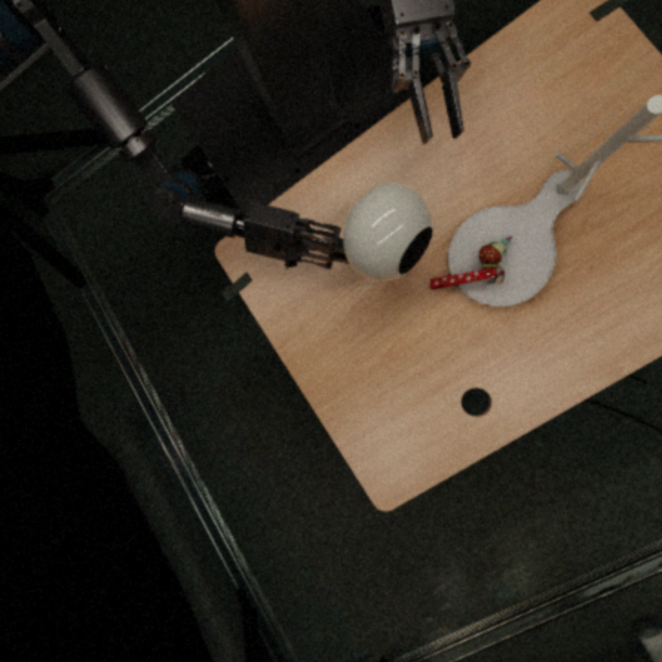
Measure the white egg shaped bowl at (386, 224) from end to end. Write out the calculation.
Actual span ≈ 13.3 cm
Opposite edges: (357, 271), (416, 192)
Span in the image = √((416 - 357)² + (271 - 192)²) = 99 px
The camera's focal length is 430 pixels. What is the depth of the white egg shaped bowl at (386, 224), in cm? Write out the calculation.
Distance from the camera = focal length · actual span / span in the image = 430 · 13.3 / 99 = 57.8 cm
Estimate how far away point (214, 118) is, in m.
1.18
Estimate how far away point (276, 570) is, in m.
1.47
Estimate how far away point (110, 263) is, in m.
1.62
